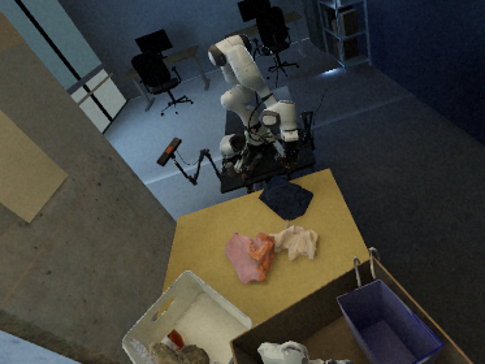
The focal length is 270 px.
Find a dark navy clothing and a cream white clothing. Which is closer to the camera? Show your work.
Dark navy clothing: pixel (278, 193), depth ≈ 145.2 cm
Cream white clothing: pixel (290, 239), depth ≈ 120.2 cm
Depths: 120.2 < 145.2
Answer: cream white clothing
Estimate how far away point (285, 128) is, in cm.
128.5
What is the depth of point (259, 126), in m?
1.729
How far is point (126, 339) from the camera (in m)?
0.915
